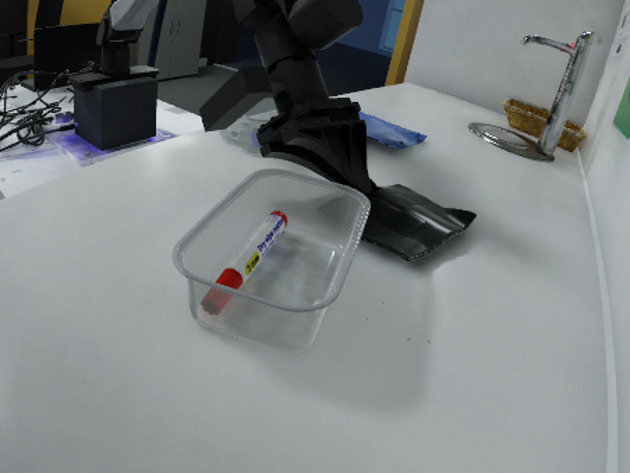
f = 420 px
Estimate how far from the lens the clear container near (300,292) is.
322 millimeters

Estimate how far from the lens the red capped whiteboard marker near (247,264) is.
313 millimeters

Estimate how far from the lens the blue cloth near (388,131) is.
712 millimeters

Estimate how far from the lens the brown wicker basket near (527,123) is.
994 millimeters

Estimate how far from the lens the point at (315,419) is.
229 millimeters

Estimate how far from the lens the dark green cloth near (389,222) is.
426 millimeters

